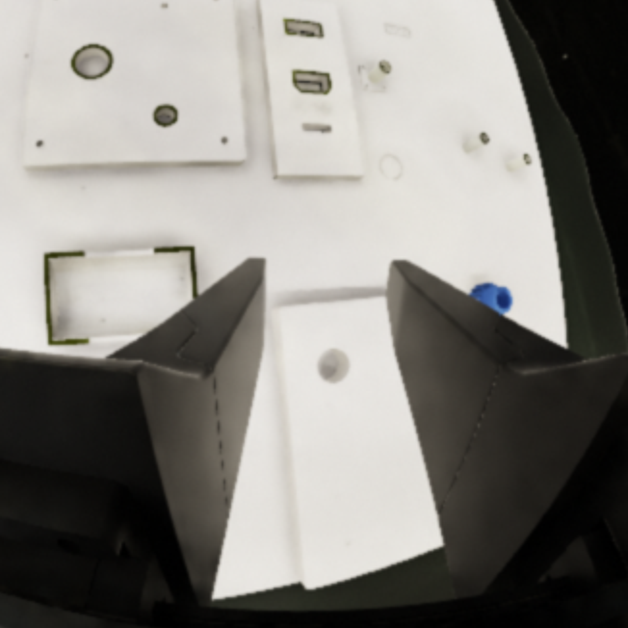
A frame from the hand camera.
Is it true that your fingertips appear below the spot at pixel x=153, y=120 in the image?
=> yes
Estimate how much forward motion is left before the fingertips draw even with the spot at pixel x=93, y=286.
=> approx. 79 millimetres
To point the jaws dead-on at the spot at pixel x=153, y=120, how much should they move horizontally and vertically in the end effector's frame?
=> left by 75 millimetres, up by 15 millimetres
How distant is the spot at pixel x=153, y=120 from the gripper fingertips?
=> approx. 147 millimetres
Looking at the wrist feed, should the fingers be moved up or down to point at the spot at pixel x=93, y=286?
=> down
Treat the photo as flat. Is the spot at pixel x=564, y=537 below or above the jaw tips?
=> below
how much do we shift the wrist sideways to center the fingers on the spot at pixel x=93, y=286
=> left by 97 millimetres
